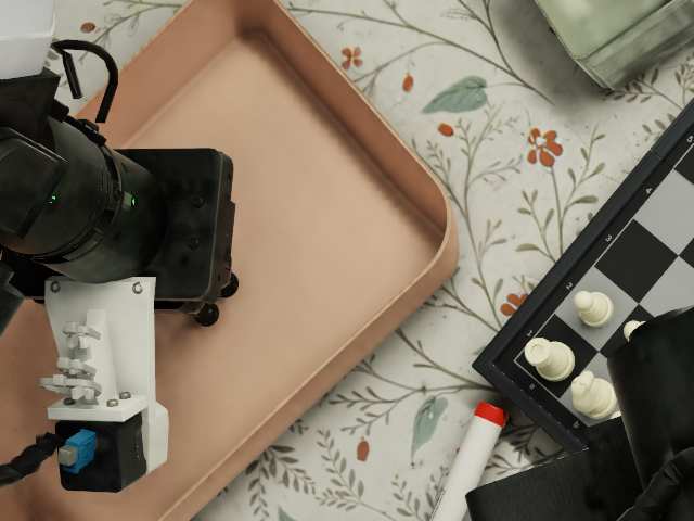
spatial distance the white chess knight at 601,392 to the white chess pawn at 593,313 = 3.5 cm
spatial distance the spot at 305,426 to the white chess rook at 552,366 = 13.6 cm
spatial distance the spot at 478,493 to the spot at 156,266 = 27.2 cm
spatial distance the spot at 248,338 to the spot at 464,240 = 11.3 cm
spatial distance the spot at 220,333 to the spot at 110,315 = 12.7 cm
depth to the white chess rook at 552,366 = 119.7 cm
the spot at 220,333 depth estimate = 129.5 cm
